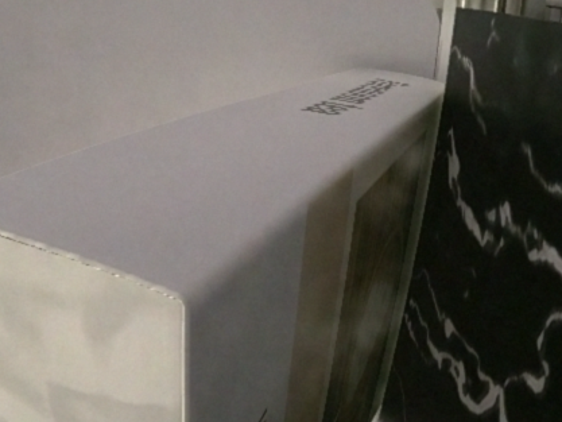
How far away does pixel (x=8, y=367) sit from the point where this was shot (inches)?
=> 2.8
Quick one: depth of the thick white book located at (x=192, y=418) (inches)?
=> 2.3
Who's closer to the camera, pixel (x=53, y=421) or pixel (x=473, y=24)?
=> pixel (x=53, y=421)
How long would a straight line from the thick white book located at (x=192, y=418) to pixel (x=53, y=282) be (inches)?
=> 0.9
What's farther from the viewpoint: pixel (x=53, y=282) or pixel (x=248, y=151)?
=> pixel (x=248, y=151)
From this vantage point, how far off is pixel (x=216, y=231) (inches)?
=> 2.7
